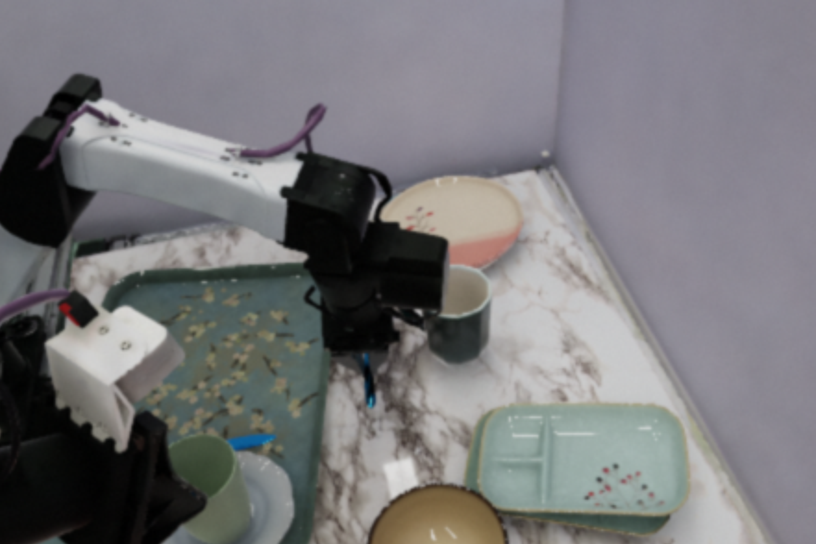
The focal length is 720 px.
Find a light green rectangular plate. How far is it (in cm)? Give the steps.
Position in the image: (535, 452)
Endpoints: (479, 454), (688, 461)
Size in the image = √((688 - 479)² + (461 - 454)²) = 209 px
Physical size ≈ 21.7 cm
Distance from the camera = focal length × physical size / size in the image = 720 × 21.7 / 209 = 74.8 cm
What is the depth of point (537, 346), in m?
0.91
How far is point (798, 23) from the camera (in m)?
0.55
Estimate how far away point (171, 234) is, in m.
1.09
